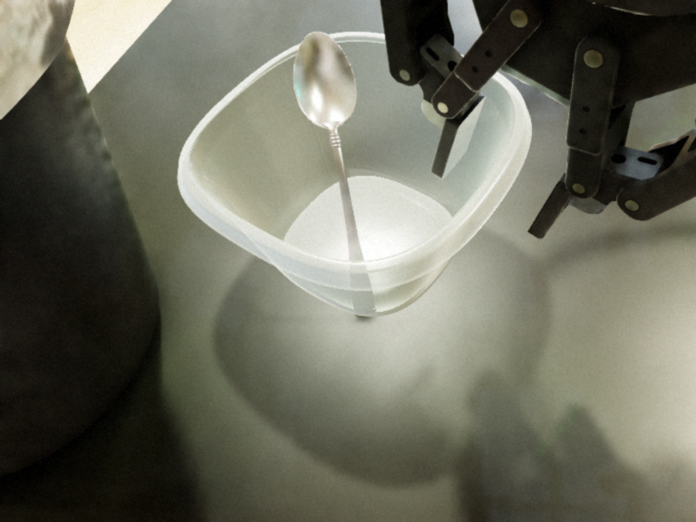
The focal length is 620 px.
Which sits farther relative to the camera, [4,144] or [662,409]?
[662,409]

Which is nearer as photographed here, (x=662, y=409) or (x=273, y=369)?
(x=662, y=409)

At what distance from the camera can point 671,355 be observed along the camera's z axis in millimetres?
313

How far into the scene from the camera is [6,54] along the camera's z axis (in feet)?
0.575

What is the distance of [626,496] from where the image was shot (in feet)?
0.908

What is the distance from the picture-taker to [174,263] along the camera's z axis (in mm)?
391

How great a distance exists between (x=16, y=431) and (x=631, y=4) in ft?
0.978

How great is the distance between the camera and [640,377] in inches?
12.15

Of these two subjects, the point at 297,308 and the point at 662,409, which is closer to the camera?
the point at 662,409

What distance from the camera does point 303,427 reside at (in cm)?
31.6

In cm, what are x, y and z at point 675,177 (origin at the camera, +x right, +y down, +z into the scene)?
(10.4, -2.6, 19.6)

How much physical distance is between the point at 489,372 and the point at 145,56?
402 mm

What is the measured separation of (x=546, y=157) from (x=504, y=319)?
5.03 inches

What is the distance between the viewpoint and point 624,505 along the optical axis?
0.275 metres

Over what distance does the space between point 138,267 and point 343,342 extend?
4.62 inches

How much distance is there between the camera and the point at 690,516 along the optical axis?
0.882ft

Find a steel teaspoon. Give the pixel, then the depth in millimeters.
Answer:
(326,88), 368 millimeters

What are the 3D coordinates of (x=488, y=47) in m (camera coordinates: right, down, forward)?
(0.045, -0.069, 0.201)
